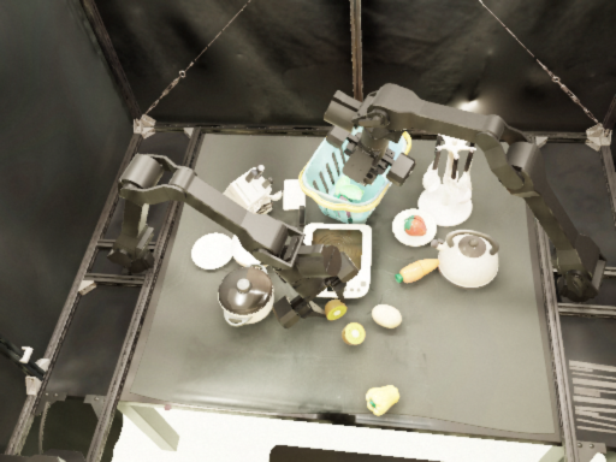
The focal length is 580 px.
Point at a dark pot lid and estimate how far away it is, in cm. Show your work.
Position in the image: (249, 285)
Opposite edges: (226, 309), (264, 271)
Size in pixels = sqrt((264 - 226)**2 + (309 - 271)**2) = 54 px
Physical size ~ 11.3 cm
Distance = focal length * physical size / size in pixels = 580 * 11.3 / 54 = 121.4 cm
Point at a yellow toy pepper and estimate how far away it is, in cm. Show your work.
Position in the image: (390, 394)
Opposite edges: (371, 406), (393, 385)
Size in pixels = sqrt((393 - 371)**2 + (406 - 385)**2) = 30 px
Physical size ~ 5.8 cm
Distance = focal length * physical size / size in pixels = 580 * 5.8 / 30 = 112.1 cm
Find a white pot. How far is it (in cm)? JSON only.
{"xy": [240, 318], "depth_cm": 119.2}
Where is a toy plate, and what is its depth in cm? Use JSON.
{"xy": [215, 252], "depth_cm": 134.9}
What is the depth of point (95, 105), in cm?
138.0
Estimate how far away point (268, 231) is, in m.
1.035
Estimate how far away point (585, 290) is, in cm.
111.8
